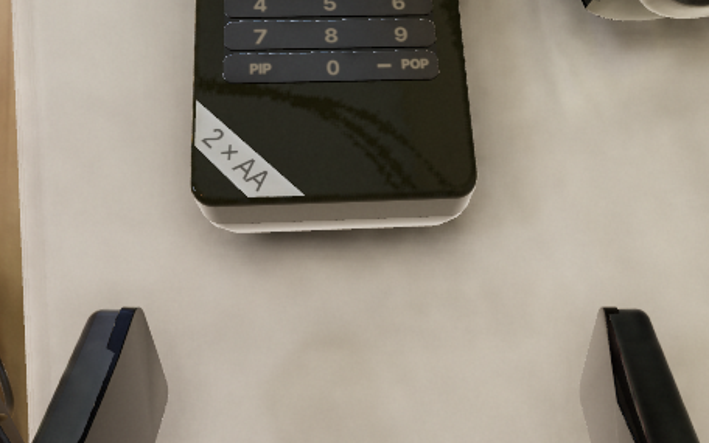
<question>What distance separates point x=122, y=193 from the black remote control at pixel x=355, y=120? No need to be exact. Tell me briefly.</question>
<answer>6 centimeters</answer>
<question>point x=90, y=212 or the black remote control at pixel x=355, y=120 nearer to camera
Answer in a sentence.</question>
<answer>It's the black remote control at pixel x=355, y=120.</answer>
<question>what is distance between point x=252, y=285 and point x=677, y=327
No need to be exact. Tell me briefly.</question>
<answer>roughly 9 centimeters</answer>
<question>Not the pixel distance, the real one: how far is point x=90, y=212 from point x=551, y=381? No need to be exact. Answer in a sentence.</question>
<answer>That's roughly 11 centimeters.</answer>
<question>What's the distance to point x=649, y=162 from the camera position? No need to be exact. Tell me briefly.</question>
<answer>Maybe 16 centimeters.</answer>
<question>What is the distance between point x=649, y=162 and point x=560, y=384, measured point to point? No need to be exact. Answer in a sentence.</question>
<answer>They're about 6 centimeters apart.</answer>
<question>In this picture, how far from the camera is point x=252, y=285? No need to be exact. Tell me briefly.</question>
<answer>Looks like 15 centimeters.</answer>
